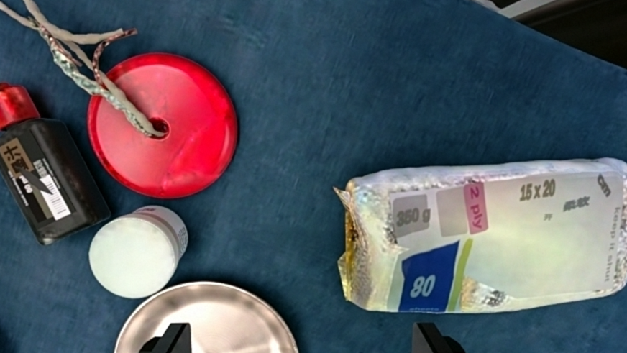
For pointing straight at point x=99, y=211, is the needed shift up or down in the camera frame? up
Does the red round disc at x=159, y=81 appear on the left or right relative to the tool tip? left
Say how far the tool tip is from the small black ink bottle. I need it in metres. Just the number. 0.202
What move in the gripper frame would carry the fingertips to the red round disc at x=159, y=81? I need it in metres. 0.092 to the left, then 0.110 up, then 0.121 forward
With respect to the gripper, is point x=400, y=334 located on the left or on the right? right
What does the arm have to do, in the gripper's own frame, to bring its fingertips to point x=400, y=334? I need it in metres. 0.077 to the right, then 0.081 down, then 0.148 forward
